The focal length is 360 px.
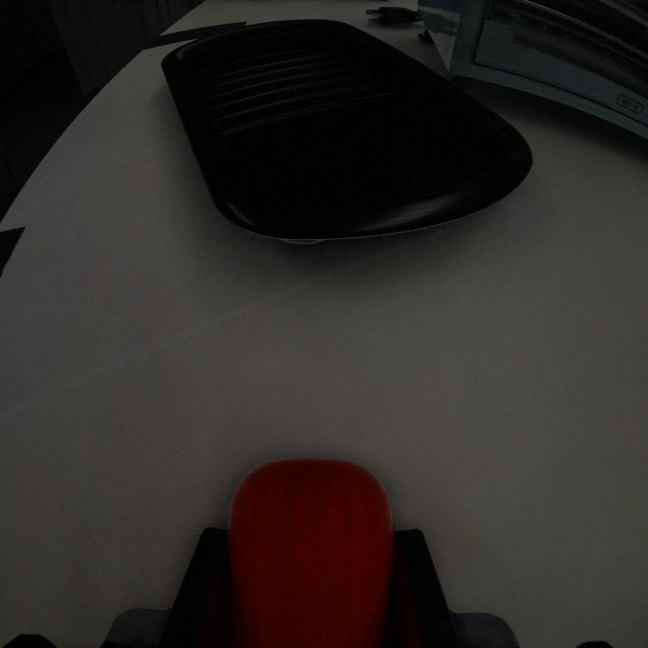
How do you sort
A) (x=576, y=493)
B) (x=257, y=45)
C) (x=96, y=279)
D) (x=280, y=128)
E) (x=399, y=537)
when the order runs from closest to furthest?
(x=399, y=537)
(x=576, y=493)
(x=96, y=279)
(x=280, y=128)
(x=257, y=45)

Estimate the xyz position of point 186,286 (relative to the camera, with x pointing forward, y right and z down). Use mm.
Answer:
(135, -54, -15)

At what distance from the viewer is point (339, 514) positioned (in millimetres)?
64

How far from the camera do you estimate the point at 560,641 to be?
0.07 m

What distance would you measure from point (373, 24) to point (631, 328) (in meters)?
0.37

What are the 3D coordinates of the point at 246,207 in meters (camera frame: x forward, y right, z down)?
(0.114, -0.026, -0.039)

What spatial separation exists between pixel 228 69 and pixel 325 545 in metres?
0.30

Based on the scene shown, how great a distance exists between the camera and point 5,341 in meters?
0.12

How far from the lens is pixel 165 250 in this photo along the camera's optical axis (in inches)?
5.64

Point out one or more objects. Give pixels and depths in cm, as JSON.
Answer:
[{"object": "black ridged tray", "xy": [258, 101], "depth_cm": 19.3}]

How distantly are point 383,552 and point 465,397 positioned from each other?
66 mm

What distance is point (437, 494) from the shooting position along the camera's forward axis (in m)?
0.10

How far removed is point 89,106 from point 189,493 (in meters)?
0.30

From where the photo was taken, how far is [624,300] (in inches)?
5.32

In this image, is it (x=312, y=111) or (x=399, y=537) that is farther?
(x=312, y=111)

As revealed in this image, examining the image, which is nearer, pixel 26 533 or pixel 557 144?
pixel 26 533

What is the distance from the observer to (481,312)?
0.429 feet

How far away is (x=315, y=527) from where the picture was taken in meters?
0.06
